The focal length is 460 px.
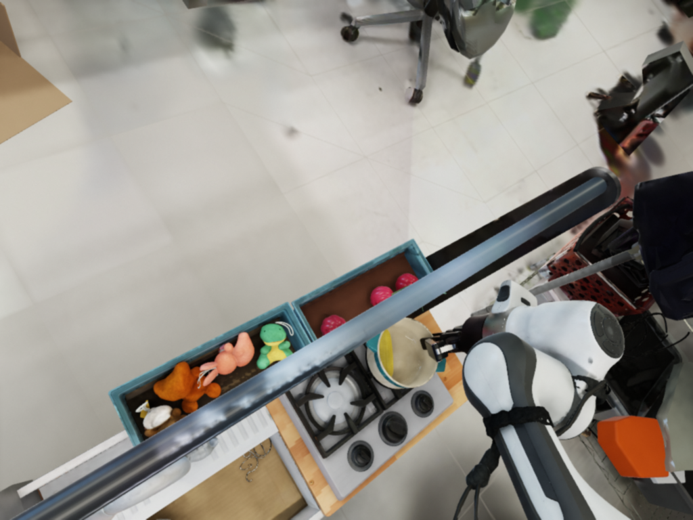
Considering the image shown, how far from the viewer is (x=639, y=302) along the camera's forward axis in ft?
4.819

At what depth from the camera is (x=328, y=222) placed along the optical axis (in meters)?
1.638

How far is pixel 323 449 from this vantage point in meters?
0.775

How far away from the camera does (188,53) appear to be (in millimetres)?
1659

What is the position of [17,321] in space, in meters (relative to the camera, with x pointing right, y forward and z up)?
(-0.846, 1.180, -0.157)

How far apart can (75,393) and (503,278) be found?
1.518 metres

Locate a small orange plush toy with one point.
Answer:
(168, 389)

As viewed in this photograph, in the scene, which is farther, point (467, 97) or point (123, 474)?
point (467, 97)

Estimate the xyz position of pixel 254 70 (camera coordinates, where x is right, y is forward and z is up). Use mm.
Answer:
(-349, 1747, 722)

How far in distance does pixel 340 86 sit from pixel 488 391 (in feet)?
5.297

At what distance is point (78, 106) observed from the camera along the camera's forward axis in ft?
4.712

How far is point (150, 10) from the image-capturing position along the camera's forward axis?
5.450ft

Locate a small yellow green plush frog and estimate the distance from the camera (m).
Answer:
(280, 353), 0.671 m

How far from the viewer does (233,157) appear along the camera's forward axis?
62.32 inches

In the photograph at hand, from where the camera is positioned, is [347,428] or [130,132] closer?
[347,428]

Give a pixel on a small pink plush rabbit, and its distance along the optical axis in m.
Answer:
(226, 355), 0.629 m

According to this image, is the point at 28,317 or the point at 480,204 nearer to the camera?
the point at 28,317

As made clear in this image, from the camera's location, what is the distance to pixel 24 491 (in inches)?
21.70

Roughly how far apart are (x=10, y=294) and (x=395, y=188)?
4.220 feet

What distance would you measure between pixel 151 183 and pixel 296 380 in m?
1.307
